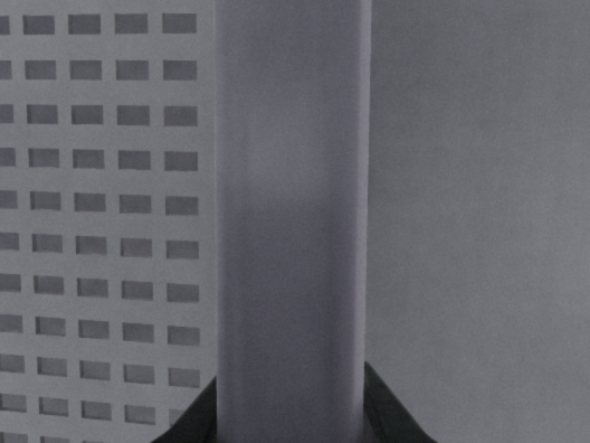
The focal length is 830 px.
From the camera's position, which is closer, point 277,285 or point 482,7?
point 277,285

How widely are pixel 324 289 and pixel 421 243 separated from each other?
0.223 meters

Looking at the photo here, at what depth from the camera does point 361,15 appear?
0.094 m

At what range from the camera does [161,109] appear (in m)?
0.208

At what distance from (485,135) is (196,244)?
0.121m

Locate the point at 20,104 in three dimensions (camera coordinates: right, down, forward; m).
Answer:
(-0.071, -0.030, 0.216)

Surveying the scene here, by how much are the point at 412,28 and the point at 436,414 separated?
14.7 centimetres

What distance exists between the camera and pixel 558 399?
0.312 meters

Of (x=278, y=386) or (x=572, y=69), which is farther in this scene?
(x=572, y=69)

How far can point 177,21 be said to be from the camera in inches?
12.75

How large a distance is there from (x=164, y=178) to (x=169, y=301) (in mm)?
32

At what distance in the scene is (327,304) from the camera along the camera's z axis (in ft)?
0.317

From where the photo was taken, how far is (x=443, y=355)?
1.047ft

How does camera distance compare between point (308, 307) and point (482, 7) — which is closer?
point (308, 307)

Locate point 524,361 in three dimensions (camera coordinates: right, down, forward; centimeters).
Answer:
(8.7, 5.3, 31.3)

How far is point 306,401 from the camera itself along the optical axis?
0.098m

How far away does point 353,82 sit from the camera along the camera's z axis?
9.4cm
